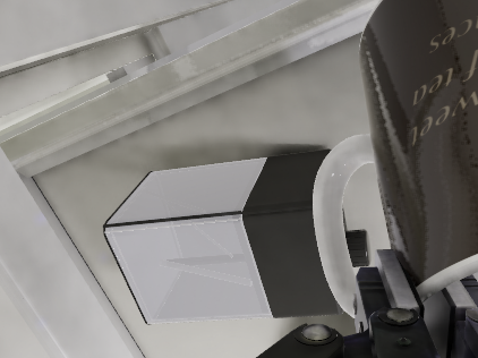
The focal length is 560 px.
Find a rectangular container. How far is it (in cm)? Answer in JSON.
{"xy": [175, 235], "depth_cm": 34.1}
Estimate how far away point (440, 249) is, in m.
0.133
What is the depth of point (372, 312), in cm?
13.3
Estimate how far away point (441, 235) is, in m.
0.134
